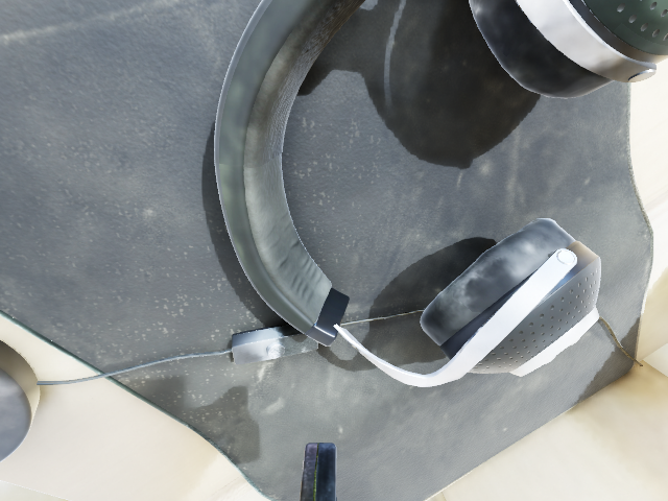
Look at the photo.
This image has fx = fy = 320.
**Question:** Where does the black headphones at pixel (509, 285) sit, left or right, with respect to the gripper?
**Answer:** The answer is right.

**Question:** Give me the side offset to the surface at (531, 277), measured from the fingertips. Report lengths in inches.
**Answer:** Roughly 4.0 in right for the surface at (531, 277).

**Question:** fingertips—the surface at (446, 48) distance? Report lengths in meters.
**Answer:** Something like 0.208 m.

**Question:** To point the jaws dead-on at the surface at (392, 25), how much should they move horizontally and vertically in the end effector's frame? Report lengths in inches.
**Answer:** Go 1.4 in right and 7.2 in up.

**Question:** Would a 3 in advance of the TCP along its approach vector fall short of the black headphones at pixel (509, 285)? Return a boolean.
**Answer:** False

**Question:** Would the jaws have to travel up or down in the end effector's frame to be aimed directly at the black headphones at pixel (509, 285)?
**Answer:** Shift up.

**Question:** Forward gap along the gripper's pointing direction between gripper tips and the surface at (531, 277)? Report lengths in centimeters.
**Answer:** 4.8 cm forward.

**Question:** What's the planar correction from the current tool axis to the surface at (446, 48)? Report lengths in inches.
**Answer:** The gripper should go 2.6 in right and 6.9 in up.

